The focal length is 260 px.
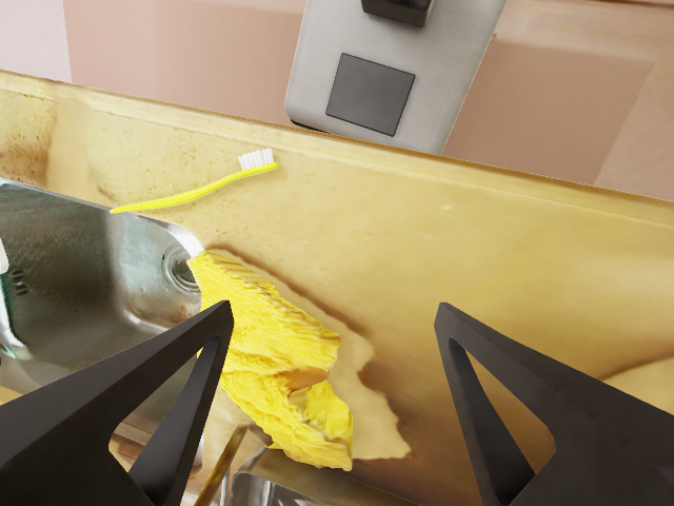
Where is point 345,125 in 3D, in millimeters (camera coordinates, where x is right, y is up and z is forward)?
(25, 351, 732)

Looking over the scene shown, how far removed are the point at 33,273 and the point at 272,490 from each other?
19.74 inches

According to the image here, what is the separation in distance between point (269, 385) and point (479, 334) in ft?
0.69

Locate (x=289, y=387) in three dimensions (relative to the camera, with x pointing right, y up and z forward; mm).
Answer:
(-41, -115, 227)

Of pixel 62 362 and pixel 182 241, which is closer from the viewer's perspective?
pixel 182 241

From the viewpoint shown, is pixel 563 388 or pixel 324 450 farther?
pixel 324 450

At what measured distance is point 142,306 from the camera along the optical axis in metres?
0.58

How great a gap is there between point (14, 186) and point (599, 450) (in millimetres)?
585

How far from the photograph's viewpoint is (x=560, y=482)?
55 mm

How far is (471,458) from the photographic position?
89 millimetres

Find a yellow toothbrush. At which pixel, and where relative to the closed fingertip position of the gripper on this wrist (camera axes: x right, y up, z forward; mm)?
(249, 168), offset (-67, 91, 89)

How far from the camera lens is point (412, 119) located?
69.2 centimetres

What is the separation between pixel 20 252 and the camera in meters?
0.41

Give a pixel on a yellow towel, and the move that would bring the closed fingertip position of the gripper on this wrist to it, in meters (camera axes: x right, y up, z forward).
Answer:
(274, 368), offset (-0.056, -0.079, 0.125)

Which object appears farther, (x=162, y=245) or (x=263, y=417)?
(x=162, y=245)

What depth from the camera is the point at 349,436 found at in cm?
24.6

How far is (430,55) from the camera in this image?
25.35 inches

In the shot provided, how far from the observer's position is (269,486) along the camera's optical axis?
327 mm

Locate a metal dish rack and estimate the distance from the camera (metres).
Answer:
(212, 485), 0.251 metres

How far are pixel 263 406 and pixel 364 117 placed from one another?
70.1 centimetres
